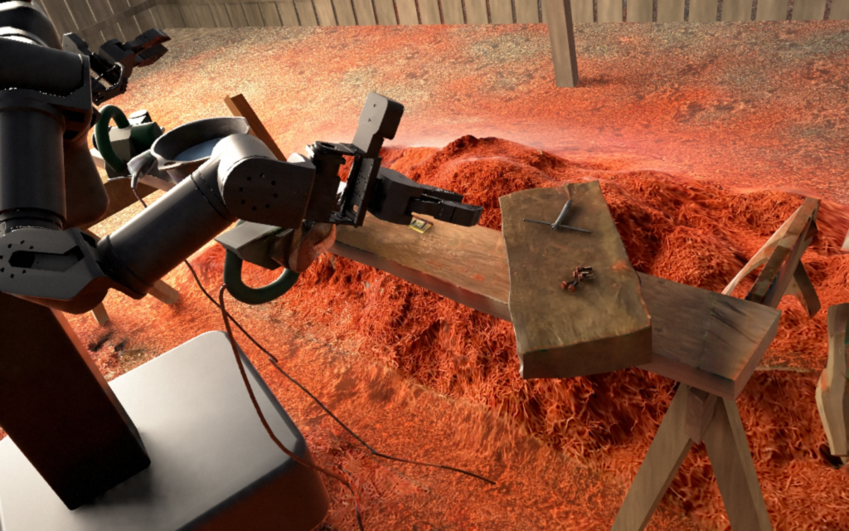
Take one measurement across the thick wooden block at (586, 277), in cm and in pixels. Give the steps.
Physical span ≈ 18.4 cm
Endpoints: (510, 290), (634, 269)
Span in pixels = sqrt((634 - 510)^2 + (290 - 269)^2) = 126 px
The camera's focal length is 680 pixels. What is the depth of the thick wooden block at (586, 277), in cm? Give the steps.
Depth = focal length * physical span / span in pixels = 680 * 18.4 / 126 = 99.3 cm
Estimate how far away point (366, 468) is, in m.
1.765
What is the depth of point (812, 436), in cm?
150.1
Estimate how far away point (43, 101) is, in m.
0.869
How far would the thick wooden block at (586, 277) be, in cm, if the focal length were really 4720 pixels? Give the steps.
Depth = focal length * physical span / span in pixels = 4720 * 18.4 / 126 = 689.3 cm
